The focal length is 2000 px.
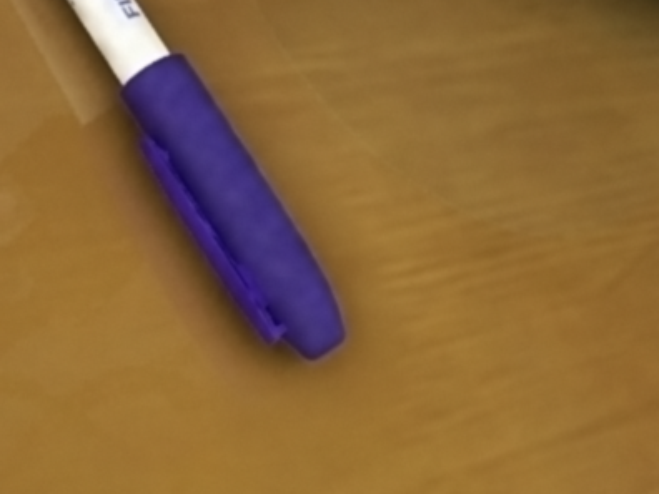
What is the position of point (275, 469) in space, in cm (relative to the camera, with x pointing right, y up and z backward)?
(-1.0, -4.0, -36.5)

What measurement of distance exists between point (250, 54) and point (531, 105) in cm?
8.0

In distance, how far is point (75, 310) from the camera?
0.355m

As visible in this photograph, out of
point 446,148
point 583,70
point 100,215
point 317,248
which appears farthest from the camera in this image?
point 583,70

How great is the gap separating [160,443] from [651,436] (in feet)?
0.413

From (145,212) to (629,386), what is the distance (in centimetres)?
12.1

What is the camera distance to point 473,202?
0.434m

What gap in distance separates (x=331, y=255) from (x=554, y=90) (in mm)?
97

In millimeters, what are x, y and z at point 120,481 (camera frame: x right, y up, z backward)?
(-36, -40, -343)

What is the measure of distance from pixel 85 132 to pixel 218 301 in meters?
0.041

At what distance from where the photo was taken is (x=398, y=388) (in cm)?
39.3

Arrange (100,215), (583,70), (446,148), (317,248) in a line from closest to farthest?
(100,215) → (317,248) → (446,148) → (583,70)

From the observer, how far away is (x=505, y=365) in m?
0.414

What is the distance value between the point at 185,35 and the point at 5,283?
8.0 cm

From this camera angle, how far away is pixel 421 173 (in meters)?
0.429

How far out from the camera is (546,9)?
48.6 centimetres

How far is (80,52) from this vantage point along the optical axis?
0.387m

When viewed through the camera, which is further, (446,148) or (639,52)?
(639,52)

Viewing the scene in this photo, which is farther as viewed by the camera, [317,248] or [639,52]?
[639,52]

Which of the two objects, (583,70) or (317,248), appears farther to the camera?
(583,70)

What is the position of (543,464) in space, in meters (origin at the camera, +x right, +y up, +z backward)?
(0.043, -0.044, -0.407)

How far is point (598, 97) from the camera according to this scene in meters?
0.480

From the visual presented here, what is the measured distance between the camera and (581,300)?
1.441 ft
